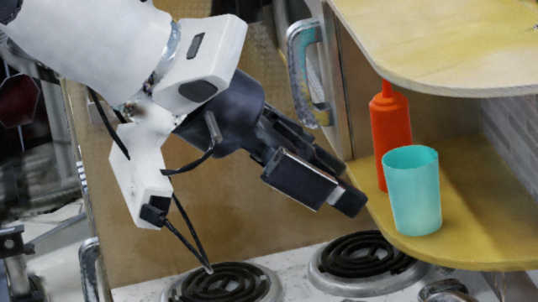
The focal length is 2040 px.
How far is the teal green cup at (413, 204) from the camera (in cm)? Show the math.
Actual size: about 7.9 cm
Opposite edges: (408, 146), (416, 236)
Apparent size = sqrt((416 - 408)^2 + (236 - 146)^2) = 90 px
Depth = focal length * actual size / apparent size = 2040 * 7.9 / 90 = 179.1 cm
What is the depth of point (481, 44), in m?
1.649
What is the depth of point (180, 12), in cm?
214.2
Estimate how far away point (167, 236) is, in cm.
224.2
